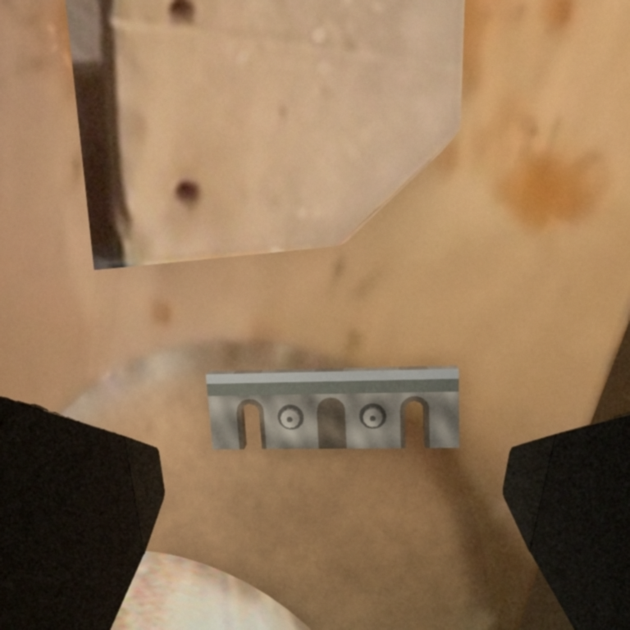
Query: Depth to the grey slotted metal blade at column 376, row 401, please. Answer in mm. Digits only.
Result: 170
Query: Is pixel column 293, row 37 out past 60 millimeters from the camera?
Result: Yes.
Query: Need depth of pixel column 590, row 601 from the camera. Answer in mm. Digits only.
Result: 72
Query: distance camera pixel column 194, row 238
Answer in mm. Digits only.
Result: 133
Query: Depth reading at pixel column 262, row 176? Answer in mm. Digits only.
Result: 129
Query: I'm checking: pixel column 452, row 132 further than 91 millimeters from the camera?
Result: Yes.
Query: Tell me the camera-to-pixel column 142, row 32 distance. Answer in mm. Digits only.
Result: 126
